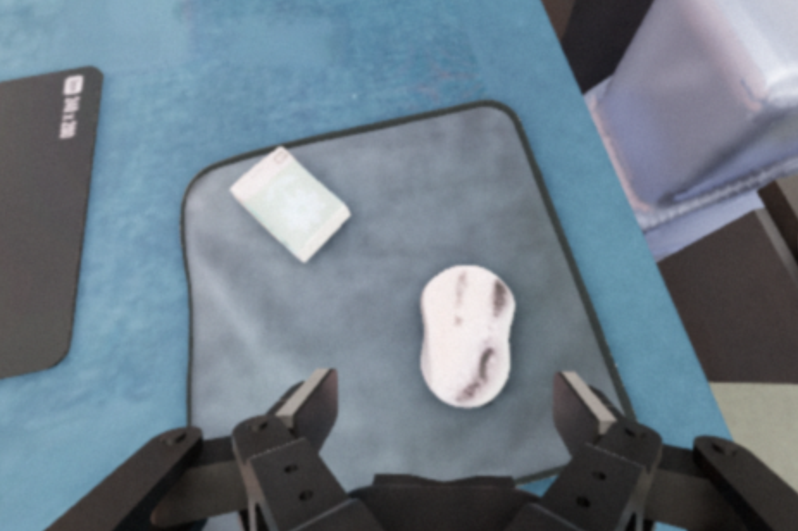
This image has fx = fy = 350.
Prompt: What depth does the camera see the white computer mouse seen at <452, 318> at, in mm? Answer in a sentence.
Response: From the lens, the white computer mouse seen at <452, 318> is about 229 mm away.

Prompt: What depth does the camera see the green tissue pack seen at <271, 202> at, in mm? Answer in a sentence.
Response: From the lens, the green tissue pack seen at <271, 202> is about 270 mm away.

Prompt: the white computer mouse seen at <452, 318> how wide
In mm, please. Answer in a sentence.
Response: The width of the white computer mouse seen at <452, 318> is 56 mm.

Prompt: will need to grip the green tissue pack seen at <271, 202>, how wide is it
In mm, please. Answer in a sentence.
Response: Edge to edge, the green tissue pack seen at <271, 202> spans 53 mm.

Prompt: Can u tell how long the white computer mouse seen at <452, 318> is
In mm, please. Answer in a sentence.
Response: Physically, the white computer mouse seen at <452, 318> is about 96 mm in length.

Prompt: What is the true length of the green tissue pack seen at <271, 202>, not its size in pixels, in mm? Answer in a sentence.
Response: End to end, the green tissue pack seen at <271, 202> spans about 84 mm.

Prompt: How much distance lies between the white computer mouse seen at <452, 318> and the green tissue pack seen at <271, 202>, point to point, in mm? Answer in a sentence.
Response: From the white computer mouse seen at <452, 318> to the green tissue pack seen at <271, 202> it is 165 mm.

